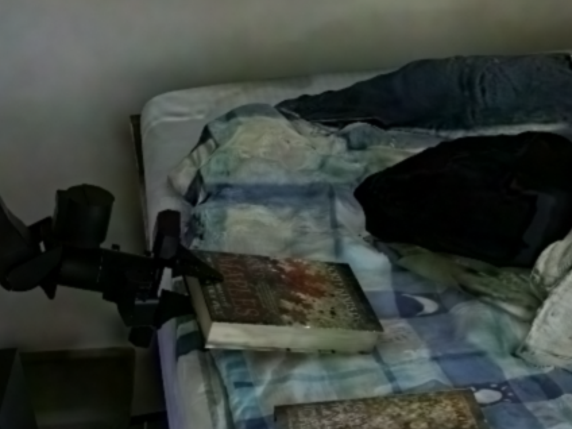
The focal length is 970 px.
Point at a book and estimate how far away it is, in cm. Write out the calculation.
Position in the image: (305, 313)
Endpoints: (188, 297), (376, 314)
Span in the image = sqrt((376 - 188)**2 + (314 - 297)**2) = 189 px
True span ~ 25.3 cm
Depth = focal length * true span / span in the image = 970 * 25.3 / 189 = 129.8 cm
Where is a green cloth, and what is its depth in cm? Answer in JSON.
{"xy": [514, 283], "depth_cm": 142.9}
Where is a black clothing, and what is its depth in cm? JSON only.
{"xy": [449, 182], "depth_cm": 144.4}
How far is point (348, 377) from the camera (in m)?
1.282
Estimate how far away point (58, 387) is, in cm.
154.6
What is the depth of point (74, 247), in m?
1.213
